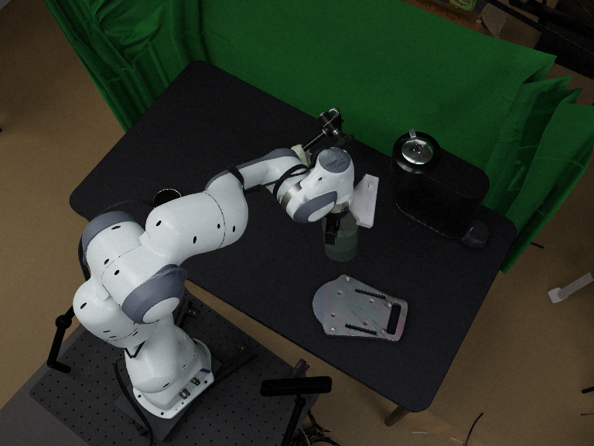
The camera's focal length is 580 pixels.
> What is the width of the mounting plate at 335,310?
0.5 feet
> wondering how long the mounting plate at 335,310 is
0.9 feet
